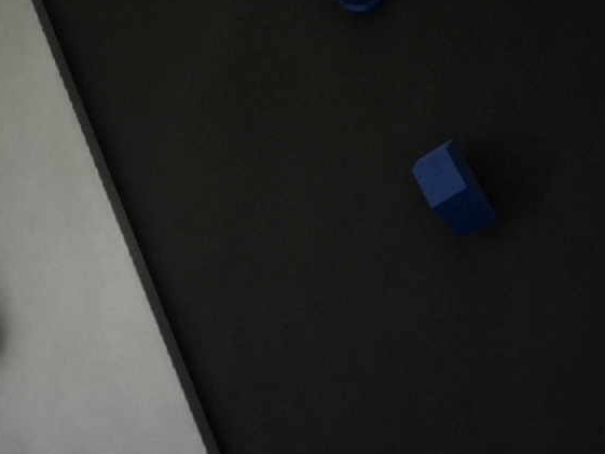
How much farther from the viewer is the surface at column 82, row 338 than the blue block near column 438, row 167?
Looks like 60 mm.
How much farther from the viewer is the surface at column 175, row 139 than the surface at column 462, row 18?
Looks like 33 mm.
Looking at this photo, what's the depth of the surface at column 292, row 87?
Maybe 225 mm.
Quick sanity check: the surface at column 498, row 286 more than 100 mm out from the camera? (Y/N)
Y
distance camera the surface at column 487, row 136
Close to 201 mm.
I'm wondering how far the surface at column 82, row 338 is from the blue block near column 438, row 167.
117 mm or so.
